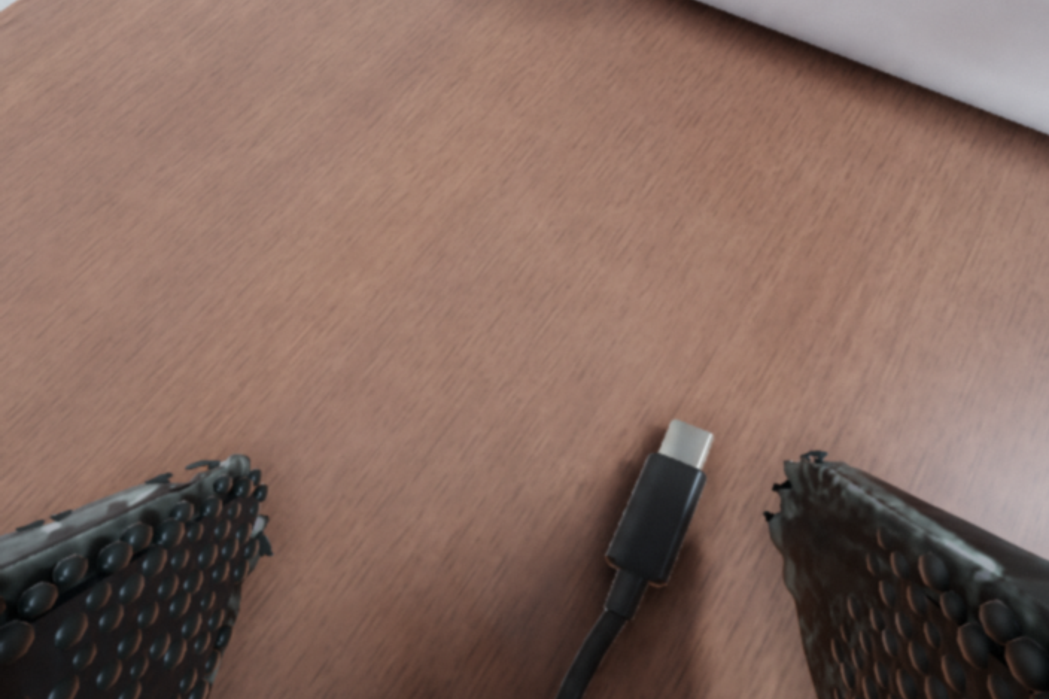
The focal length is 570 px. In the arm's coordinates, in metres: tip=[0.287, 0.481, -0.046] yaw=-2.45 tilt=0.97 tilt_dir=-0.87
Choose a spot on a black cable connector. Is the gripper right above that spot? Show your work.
Black cable connector: pixel (660, 479)
Where the gripper would land: (534, 522)
Offset right in the picture: about 0.022 m
Offset up in the picture: about 0.006 m
Picture right, in the arm's axes = (cos(yaw), sin(yaw)) = (cos(-2.45), sin(-2.45)) = (-0.770, -0.638)
Picture up, in the arm's axes = (-sin(yaw), cos(yaw)) = (0.638, -0.770)
Move = offset right * picture right + offset up * picture up = 0.022 * (-0.770, -0.638) + 0.006 * (0.638, -0.770) = (-0.013, -0.019) m
Goal = tip + move = (0.287, 0.481) + (-0.013, -0.019) = (0.274, 0.462) m
Length of the move = sqrt((-0.013)^2 + (-0.019)^2) = 0.023 m
Lined up (within 0.02 m)? 0.023 >= 0.02, so no
